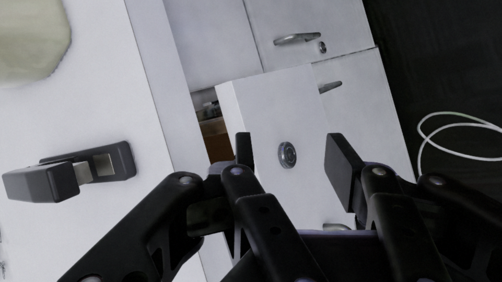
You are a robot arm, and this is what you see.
Q: Do I correct left or right to get aligned with the black stapler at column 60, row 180?
A: Left
Q: If the hand keeps moving straight where it points, how far until the fingertips are level with the black stapler? Measure in cm. Round it. Don't use digits.
A: Five centimetres
Q: Give me the fingertip distance to the point at column 313, row 87. Measure in cm. Round it. Don't use digits.
A: Twenty-two centimetres
Q: What is the fingertip distance to the point at column 148, row 156? Measure in cm. Round it. Don't use digits.
A: Thirteen centimetres
Q: In the eye-in-hand camera, how far vertically is the black stapler from the gripper's approach line? Measure in cm. Round it. Don't use digits.
A: Five centimetres down
